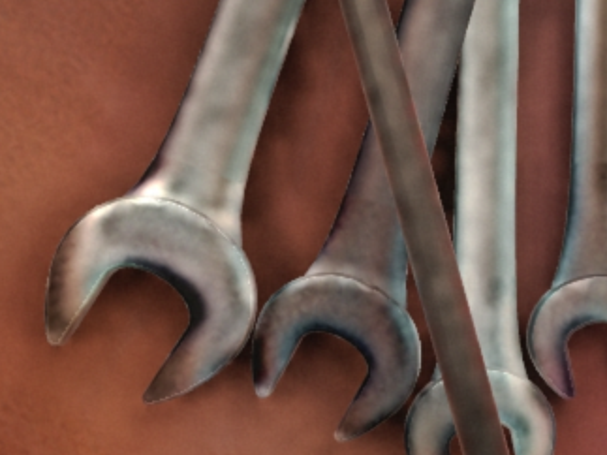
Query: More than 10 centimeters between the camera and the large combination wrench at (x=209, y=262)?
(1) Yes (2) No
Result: 1
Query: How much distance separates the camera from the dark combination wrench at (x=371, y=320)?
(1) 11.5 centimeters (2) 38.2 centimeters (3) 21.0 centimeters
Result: 3
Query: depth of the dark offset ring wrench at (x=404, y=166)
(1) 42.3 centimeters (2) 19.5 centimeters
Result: 2
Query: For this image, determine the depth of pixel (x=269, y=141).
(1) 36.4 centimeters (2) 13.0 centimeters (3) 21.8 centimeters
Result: 3
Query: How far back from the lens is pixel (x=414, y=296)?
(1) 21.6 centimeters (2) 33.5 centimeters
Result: 1
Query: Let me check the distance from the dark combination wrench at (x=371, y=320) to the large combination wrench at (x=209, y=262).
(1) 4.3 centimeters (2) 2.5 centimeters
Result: 2
